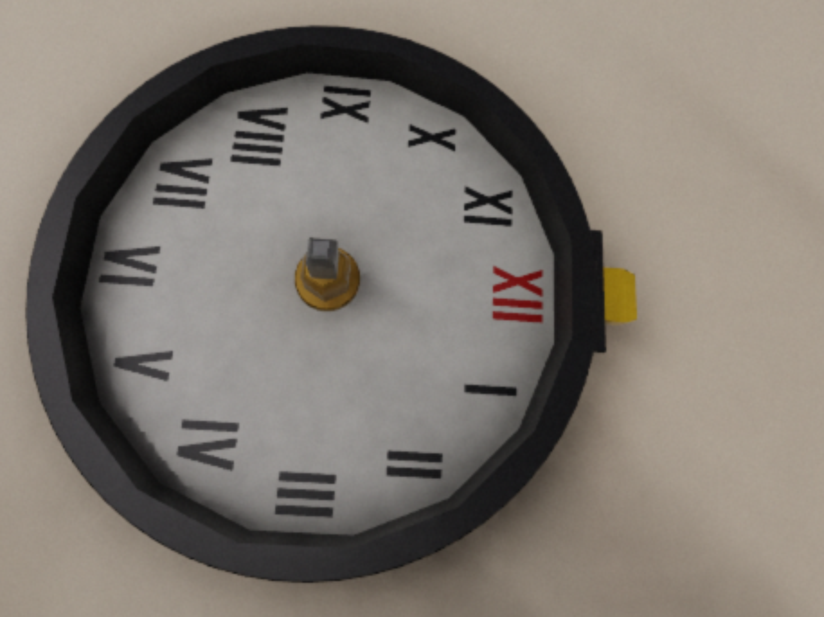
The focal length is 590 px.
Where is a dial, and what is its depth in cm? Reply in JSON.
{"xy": [281, 274], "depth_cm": 10.9}
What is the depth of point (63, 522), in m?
0.108
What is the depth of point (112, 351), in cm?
10.3
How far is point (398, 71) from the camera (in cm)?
11.7
